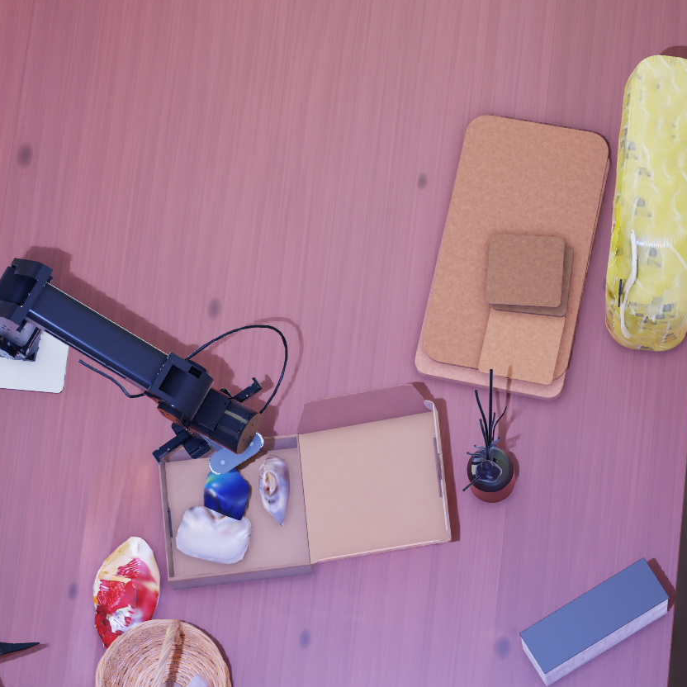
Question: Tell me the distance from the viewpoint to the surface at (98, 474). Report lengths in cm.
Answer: 452 cm.

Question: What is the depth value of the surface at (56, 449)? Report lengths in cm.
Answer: 453 cm.

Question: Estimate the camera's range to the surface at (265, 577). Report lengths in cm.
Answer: 444 cm.

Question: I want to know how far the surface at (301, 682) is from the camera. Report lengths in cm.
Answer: 442 cm.

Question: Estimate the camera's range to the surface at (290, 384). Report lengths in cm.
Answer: 453 cm.

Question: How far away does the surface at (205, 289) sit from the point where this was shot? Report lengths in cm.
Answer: 458 cm.

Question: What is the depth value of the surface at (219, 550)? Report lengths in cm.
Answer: 444 cm.

